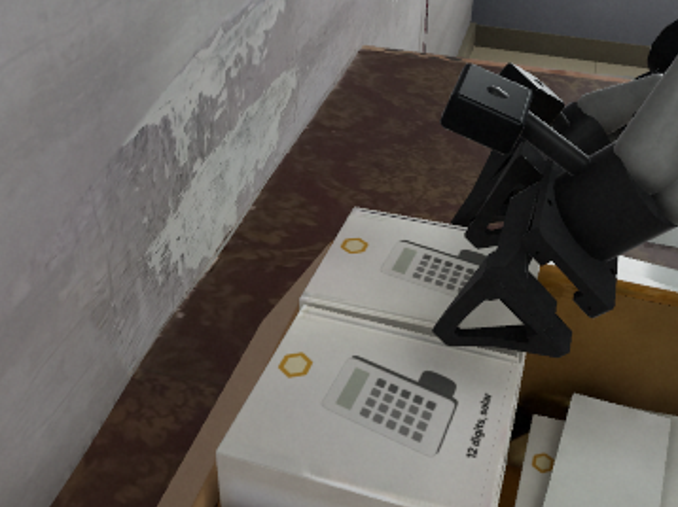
Along the camera's viewing axis, the spot at pixel x=391, y=316 is 22 inches out.
The distance from the camera to the spot at pixel x=622, y=449 comes out to 26 inches.
Looking at the spot at pixel x=235, y=250 and the spot at pixel x=108, y=439, the camera sits closer to the spot at pixel x=108, y=439.
The spot at pixel x=391, y=316 and the spot at pixel x=425, y=137 sit about 31 inches from each other.
The distance from the camera to the spot at pixel x=285, y=352 is 21 inches.
Measured from the camera, the spot at pixel x=74, y=46 is 27 inches away.
